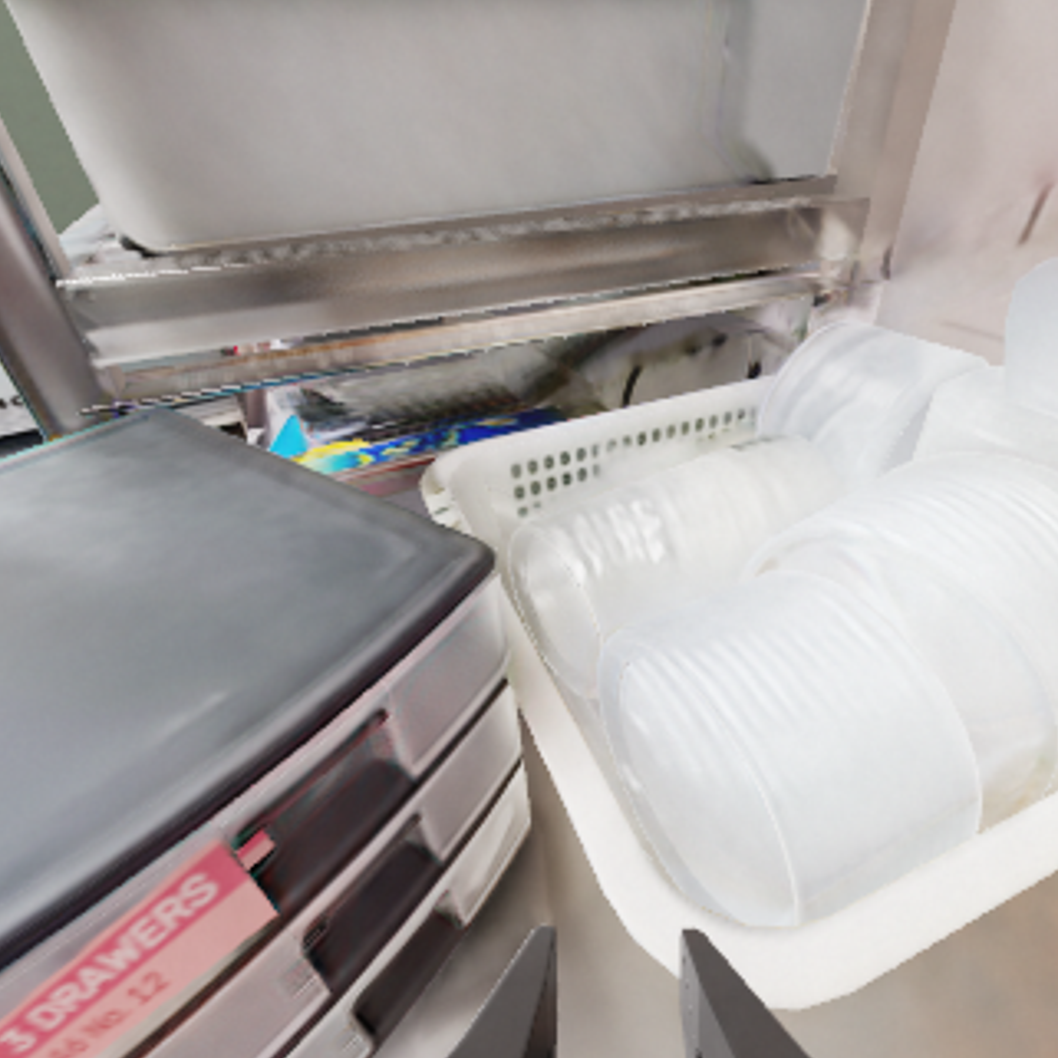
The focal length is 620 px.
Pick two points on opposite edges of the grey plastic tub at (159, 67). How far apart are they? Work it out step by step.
True size ≈ 42.3 cm
Opposite edges: (36, 66), (843, 100)
Size in pixels = √((843 - 36)² + (100 - 66)²) = 808 px
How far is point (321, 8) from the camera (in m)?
0.273
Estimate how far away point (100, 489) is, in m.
0.244
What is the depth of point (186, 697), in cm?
15.5
